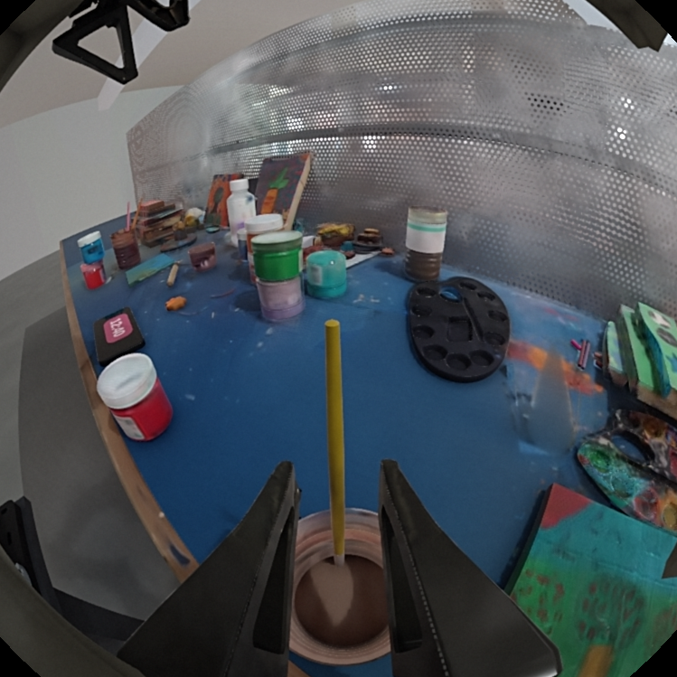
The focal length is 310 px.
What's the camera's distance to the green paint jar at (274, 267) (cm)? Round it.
36 cm
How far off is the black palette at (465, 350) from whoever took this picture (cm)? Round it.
32 cm
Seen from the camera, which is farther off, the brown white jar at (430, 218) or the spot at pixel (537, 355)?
the brown white jar at (430, 218)
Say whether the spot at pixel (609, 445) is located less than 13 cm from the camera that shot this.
no
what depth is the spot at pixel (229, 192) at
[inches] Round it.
33 in
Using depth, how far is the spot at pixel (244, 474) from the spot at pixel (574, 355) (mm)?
399 mm
